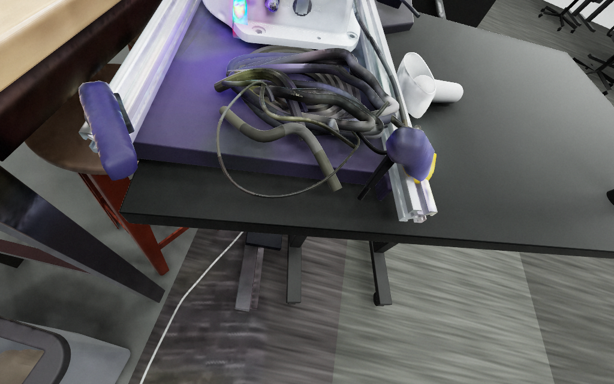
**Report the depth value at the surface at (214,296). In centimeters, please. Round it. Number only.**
107

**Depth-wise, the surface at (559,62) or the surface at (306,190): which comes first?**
surface at (306,190)

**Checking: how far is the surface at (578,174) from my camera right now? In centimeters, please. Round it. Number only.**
40

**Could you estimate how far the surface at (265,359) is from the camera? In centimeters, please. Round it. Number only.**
101

